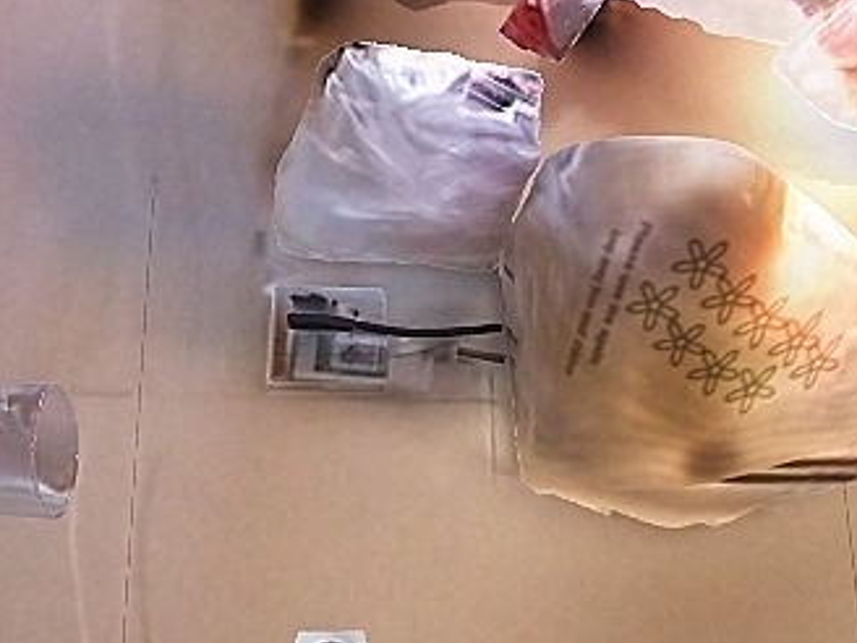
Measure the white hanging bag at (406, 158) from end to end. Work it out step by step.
Physical size ≈ 19.6 cm
Endpoints: (290, 144), (532, 174)
Size in the image = √((532 - 290)² + (174 - 144)²) = 244 px
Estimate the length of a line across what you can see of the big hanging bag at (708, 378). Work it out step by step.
Physical size ≈ 27.4 cm
Endpoints: (628, 514), (814, 202)
Size in the image = √((814 - 628)² + (514 - 202)²) = 363 px
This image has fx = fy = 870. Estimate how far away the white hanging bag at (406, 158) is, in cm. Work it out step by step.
Distance from the camera = focal length × physical size / size in the image = 870 × 19.6 / 244 = 69.9 cm
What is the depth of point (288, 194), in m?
0.730
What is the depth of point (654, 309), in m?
0.599
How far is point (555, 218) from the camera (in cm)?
64.0
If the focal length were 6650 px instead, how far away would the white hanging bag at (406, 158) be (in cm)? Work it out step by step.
Distance from the camera = focal length × physical size / size in the image = 6650 × 19.6 / 244 = 534.2 cm
